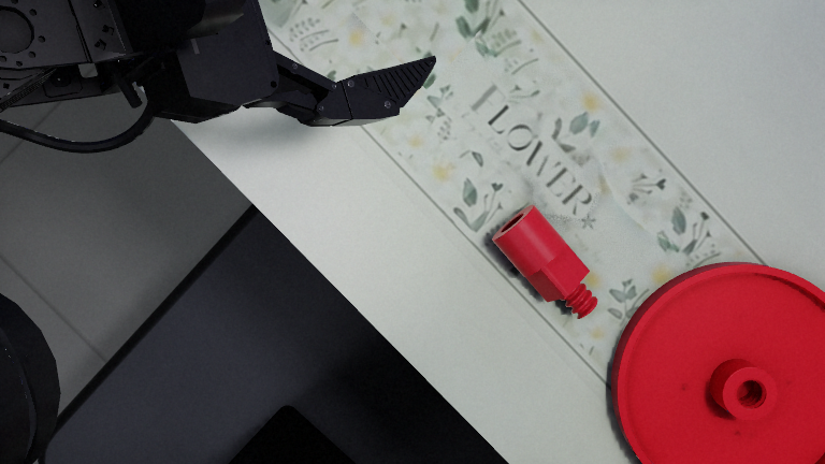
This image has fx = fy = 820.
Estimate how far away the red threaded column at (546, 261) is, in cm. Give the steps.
Actual size ≈ 9.5 cm
Endpoints: (510, 219), (589, 312)
Apparent size = sqrt((589 - 510)^2 + (312 - 219)^2) = 122 px
Distance from the camera = focal length * actual size / apparent size = 820 * 9.5 / 122 = 63.9 cm
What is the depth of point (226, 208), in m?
1.406
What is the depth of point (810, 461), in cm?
66.7
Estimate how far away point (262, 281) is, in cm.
109.5
